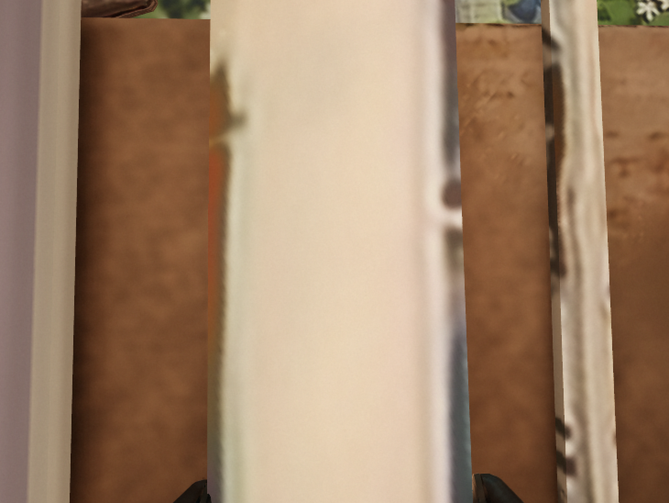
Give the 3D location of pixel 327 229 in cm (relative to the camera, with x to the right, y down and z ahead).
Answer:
(-0.1, -0.3, 9.0)

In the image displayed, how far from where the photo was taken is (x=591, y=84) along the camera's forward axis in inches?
5.67

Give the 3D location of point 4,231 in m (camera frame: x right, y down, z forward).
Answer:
(-0.072, -0.004, 0.139)

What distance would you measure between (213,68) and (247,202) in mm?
21

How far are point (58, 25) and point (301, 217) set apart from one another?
87mm

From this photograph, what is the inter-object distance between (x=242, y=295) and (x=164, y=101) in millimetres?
76

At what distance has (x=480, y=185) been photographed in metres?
0.146

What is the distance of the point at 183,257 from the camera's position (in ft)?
0.471

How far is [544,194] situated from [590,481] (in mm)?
67

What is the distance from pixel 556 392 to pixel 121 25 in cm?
13.4

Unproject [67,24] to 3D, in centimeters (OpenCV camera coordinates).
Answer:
(-5.9, -5.0, 14.0)

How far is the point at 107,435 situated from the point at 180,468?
0.059ft

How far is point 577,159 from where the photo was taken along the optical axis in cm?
14.1

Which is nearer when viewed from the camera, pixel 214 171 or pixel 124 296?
pixel 214 171

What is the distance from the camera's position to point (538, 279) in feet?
0.471

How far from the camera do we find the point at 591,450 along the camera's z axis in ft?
0.441

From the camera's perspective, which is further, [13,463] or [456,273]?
[13,463]

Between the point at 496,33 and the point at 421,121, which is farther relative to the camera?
the point at 496,33

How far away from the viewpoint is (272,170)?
3.60 inches

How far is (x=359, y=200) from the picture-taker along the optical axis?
90 mm

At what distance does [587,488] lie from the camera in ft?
0.438
